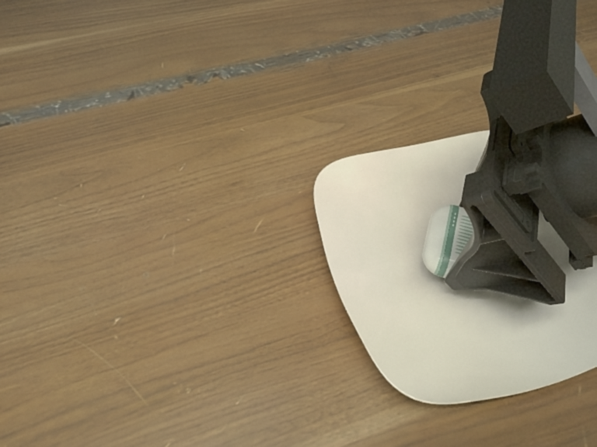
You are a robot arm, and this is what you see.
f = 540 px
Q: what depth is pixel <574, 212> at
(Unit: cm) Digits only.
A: 29.0
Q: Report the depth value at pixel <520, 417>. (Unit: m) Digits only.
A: 0.353
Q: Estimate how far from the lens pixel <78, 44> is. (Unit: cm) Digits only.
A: 54.0
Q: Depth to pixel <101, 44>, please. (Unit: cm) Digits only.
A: 54.2
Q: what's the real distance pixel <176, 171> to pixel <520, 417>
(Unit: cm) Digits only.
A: 32.0
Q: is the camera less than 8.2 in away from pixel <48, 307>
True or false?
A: false
